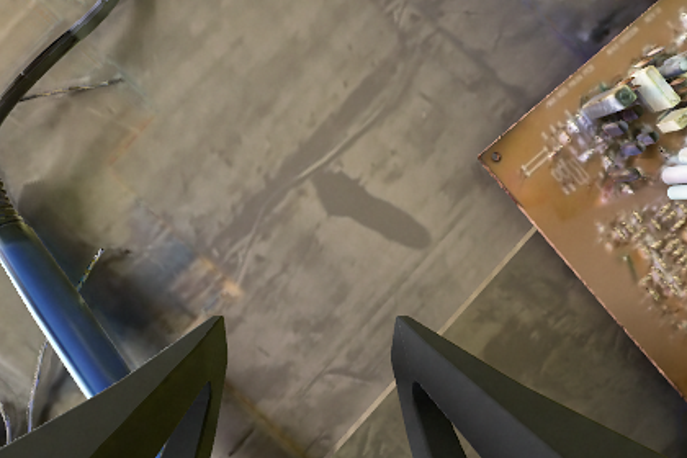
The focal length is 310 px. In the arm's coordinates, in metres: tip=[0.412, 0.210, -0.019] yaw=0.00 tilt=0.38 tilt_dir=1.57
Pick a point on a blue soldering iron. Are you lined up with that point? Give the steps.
Blue soldering iron: at (17, 255)
Spot straight below the gripper: (306, 292)
Offset right in the picture ~ -0.106 m
Offset up in the picture ~ 0.017 m
Picture right, in the arm's axes = (cos(yaw), sin(yaw)) = (cos(0.00), sin(0.00)) = (1.000, 0.000)
Picture up, in the arm's axes = (-sin(yaw), cos(yaw)) = (0.000, 1.000)
Move = offset right * picture right + offset up * picture up = -0.106 * (1.000, 0.000) + 0.017 * (0.000, 1.000) = (-0.106, 0.017) m
Goal = tip + move = (0.412, 0.210) + (-0.106, 0.017) = (0.306, 0.227) m
Length of the move = sqrt((-0.106)**2 + 0.017**2) = 0.107 m
Lined up (within 0.02 m)? 0.107 >= 0.02, so no
